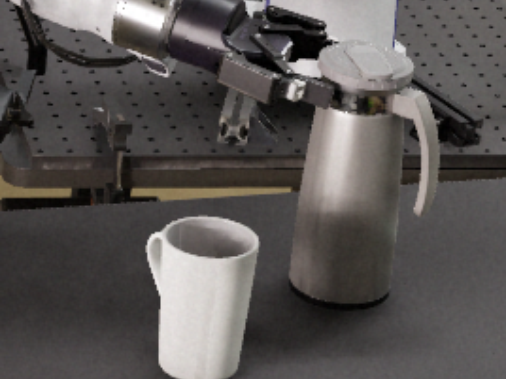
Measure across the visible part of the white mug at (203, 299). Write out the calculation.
True span ≈ 7.6 cm
Edges: (160, 299), (248, 299)
Span in the image = 248 - 160 = 88 px
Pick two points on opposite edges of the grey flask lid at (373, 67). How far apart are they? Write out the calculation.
True span ≈ 8.8 cm
Edges: (319, 56), (413, 75)
Span in the image = √((413 - 319)² + (75 - 56)²) = 96 px
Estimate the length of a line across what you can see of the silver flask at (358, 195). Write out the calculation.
True span ≈ 12.3 cm
Edges: (300, 186), (430, 207)
Span in the image = √((430 - 300)² + (207 - 186)²) = 132 px
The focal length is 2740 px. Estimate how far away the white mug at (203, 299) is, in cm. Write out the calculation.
Depth = focal length × true span / span in the image = 2740 × 7.6 / 88 = 236.6 cm
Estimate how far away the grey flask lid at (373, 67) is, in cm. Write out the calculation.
Depth = focal length × true span / span in the image = 2740 × 8.8 / 96 = 251.2 cm
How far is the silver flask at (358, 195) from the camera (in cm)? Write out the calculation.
Depth = focal length × true span / span in the image = 2740 × 12.3 / 132 = 255.3 cm
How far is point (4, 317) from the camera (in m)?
2.450
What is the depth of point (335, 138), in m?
2.489
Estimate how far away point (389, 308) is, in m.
2.565
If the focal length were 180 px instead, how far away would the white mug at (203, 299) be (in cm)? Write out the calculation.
Depth = focal length × true span / span in the image = 180 × 7.6 / 88 = 15.5 cm
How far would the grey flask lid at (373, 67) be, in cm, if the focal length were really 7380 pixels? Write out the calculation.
Depth = focal length × true span / span in the image = 7380 × 8.8 / 96 = 676.5 cm
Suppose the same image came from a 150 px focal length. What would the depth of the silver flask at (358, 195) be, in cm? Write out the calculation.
Depth = focal length × true span / span in the image = 150 × 12.3 / 132 = 14.0 cm
